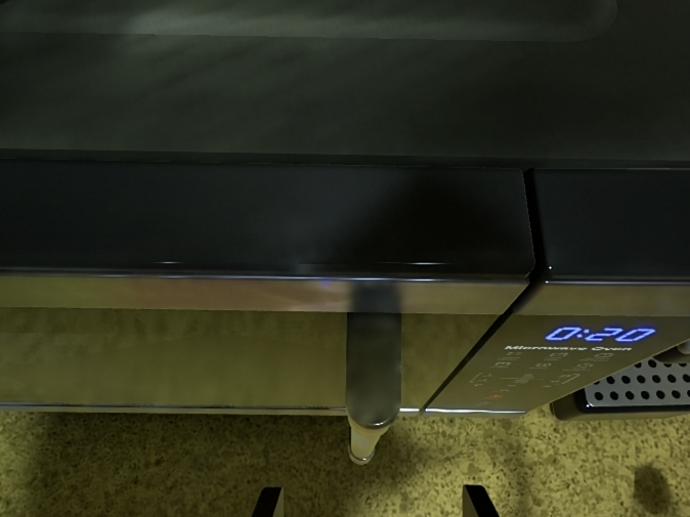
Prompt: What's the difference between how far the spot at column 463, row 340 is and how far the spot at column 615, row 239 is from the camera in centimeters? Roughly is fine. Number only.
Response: 6

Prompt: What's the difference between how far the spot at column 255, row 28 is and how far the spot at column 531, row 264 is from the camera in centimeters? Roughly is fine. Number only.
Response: 3

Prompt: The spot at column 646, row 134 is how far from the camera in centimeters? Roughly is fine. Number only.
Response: 14

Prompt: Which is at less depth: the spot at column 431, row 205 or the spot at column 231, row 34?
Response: spot at column 431, row 205

